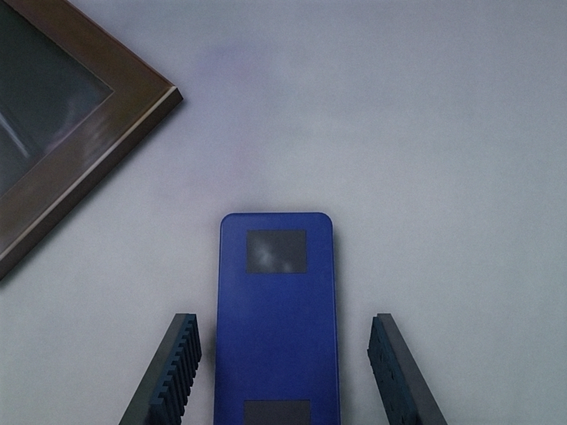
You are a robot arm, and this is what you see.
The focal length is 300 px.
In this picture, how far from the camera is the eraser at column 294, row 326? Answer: 13.5 centimeters
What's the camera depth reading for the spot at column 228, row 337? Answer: 13.4 centimeters
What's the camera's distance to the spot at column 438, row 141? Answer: 17.9 centimeters
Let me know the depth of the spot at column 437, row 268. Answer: 16.3 centimeters
